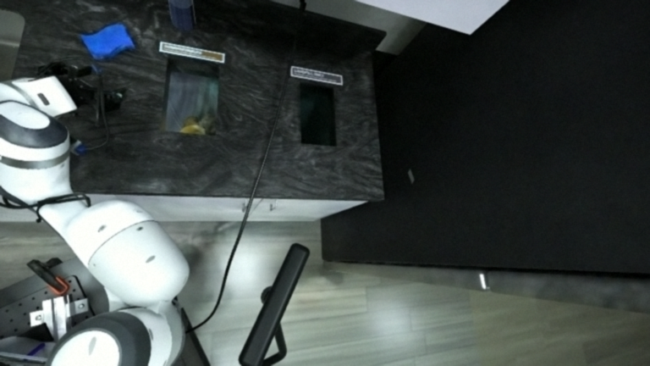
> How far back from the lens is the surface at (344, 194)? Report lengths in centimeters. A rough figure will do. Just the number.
95
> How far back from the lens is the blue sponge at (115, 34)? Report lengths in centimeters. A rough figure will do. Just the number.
79
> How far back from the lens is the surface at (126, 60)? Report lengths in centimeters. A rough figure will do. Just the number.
80
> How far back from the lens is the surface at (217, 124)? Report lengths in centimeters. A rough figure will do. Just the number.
85
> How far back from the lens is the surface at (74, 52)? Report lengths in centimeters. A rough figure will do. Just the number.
76
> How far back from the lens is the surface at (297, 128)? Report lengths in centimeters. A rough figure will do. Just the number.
94
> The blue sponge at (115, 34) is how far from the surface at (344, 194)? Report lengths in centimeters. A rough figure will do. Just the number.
81
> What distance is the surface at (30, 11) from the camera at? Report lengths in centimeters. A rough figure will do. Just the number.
75
